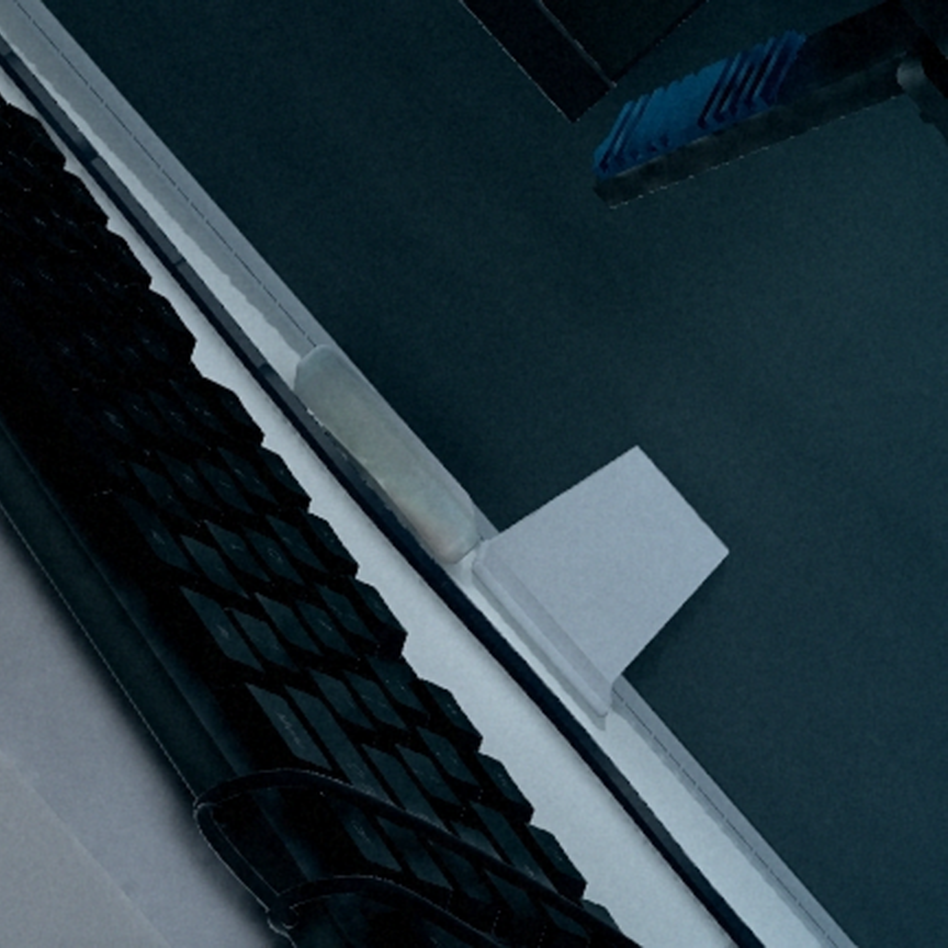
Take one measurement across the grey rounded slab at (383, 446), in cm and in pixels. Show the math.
Real size ~ 6.8 cm
Opposite edges: (304, 357), (473, 547)
Size in the image = sqrt((473 - 304)**2 + (547 - 357)**2) = 254 px
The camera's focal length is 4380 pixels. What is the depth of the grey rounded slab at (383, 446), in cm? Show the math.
Distance from the camera = focal length * real size / size in the image = 4380 * 6.8 / 254 = 117.3 cm
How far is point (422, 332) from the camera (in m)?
1.242
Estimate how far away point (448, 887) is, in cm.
77.5
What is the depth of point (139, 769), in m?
0.737
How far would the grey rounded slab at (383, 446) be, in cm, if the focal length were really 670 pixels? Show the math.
Distance from the camera = focal length * real size / size in the image = 670 * 6.8 / 254 = 17.9 cm
